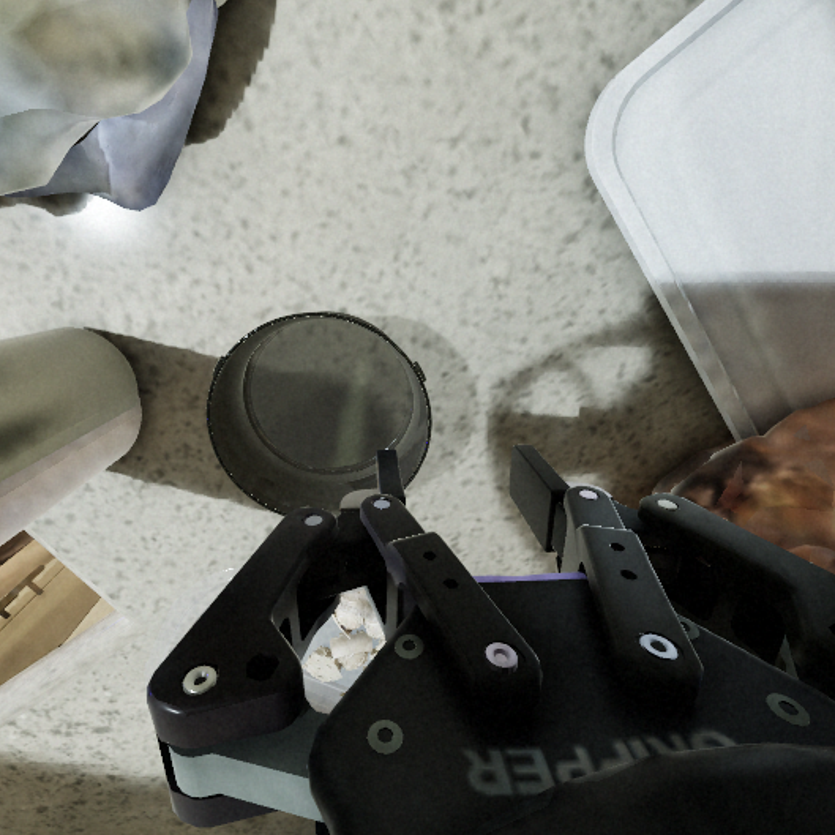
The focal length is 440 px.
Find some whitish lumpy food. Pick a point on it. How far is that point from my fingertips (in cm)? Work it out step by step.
Where the fingertips would meet: pixel (452, 469), depth: about 17.2 cm
Whitish lumpy food: pixel (344, 649), depth: about 30.1 cm
Forward = object depth - fingertip depth = 30.1 - 17.2 = 12.9 cm
Right of the fingertips: about -5.4 cm
Down from the fingertips: about 14.2 cm
Straight-line distance = sqrt(forward^2 + right^2 + down^2) = sqrt(12.9^2 + (-5.4)^2 + 14.2^2) = 19.9 cm
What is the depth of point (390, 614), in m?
0.104
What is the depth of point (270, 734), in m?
0.071
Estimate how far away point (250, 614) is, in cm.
8.4
